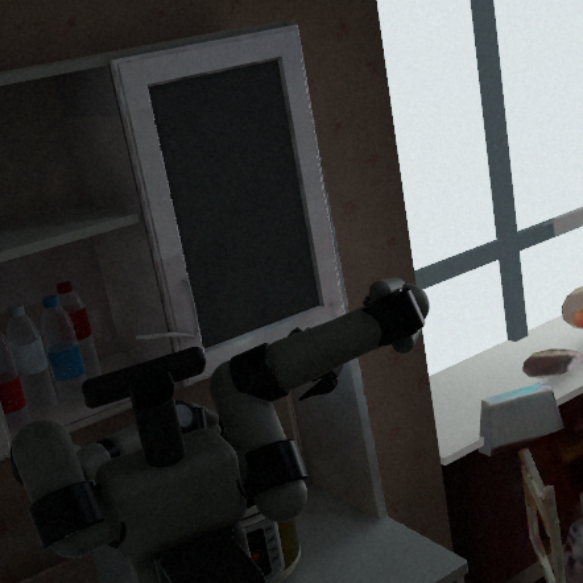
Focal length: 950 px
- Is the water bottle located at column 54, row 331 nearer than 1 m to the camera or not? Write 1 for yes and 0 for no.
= 0
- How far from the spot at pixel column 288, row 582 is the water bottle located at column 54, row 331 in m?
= 0.75
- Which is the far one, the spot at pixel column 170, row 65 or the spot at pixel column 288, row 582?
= spot at pixel column 288, row 582
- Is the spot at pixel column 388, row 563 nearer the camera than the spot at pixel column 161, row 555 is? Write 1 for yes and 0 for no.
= 0
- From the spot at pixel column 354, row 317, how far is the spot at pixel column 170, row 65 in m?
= 0.66
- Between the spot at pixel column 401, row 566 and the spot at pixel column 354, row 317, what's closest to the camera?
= spot at pixel column 354, row 317
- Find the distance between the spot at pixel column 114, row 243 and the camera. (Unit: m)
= 1.96
